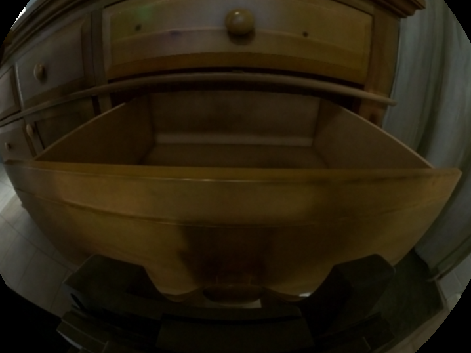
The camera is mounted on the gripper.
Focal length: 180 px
What's the lateral misalignment of the drawer at pixel (314, 35) relative to the jaws?
A: 142 mm to the left
B: 142 mm to the right
B
gripper pushed 200 mm where it points... still short of the drawer at pixel (314, 35)?
A: No
B: Yes
A
In the eye-in-hand camera, how far vertically is the drawer at pixel (314, 35) from the gripper's approach line?
A: 296 mm up
B: 296 mm down
A
